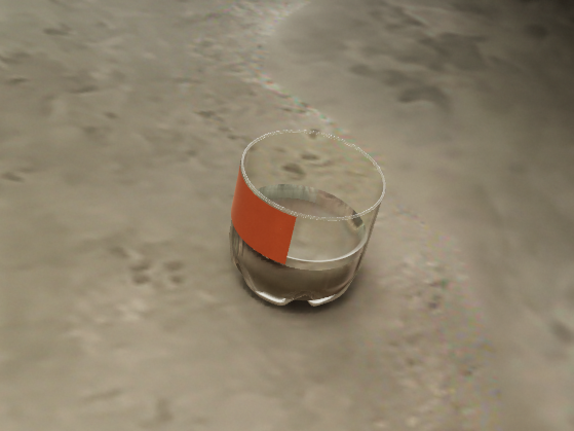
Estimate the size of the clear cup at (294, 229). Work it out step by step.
Physical size ≈ 7.5 cm
Opposite edges: (271, 303), (326, 133)
Apparent size = √((326 - 271)² + (303 - 133)²) = 179 px
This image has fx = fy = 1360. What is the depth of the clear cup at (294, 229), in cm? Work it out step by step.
Depth = focal length × physical size / apparent size = 1360 × 7.5 / 179 = 57.0 cm
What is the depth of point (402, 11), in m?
0.780
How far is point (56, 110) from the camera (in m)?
0.637
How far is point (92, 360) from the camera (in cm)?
51.7
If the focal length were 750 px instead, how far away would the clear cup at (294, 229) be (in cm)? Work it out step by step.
Depth = focal length × physical size / apparent size = 750 × 7.5 / 179 = 31.4 cm
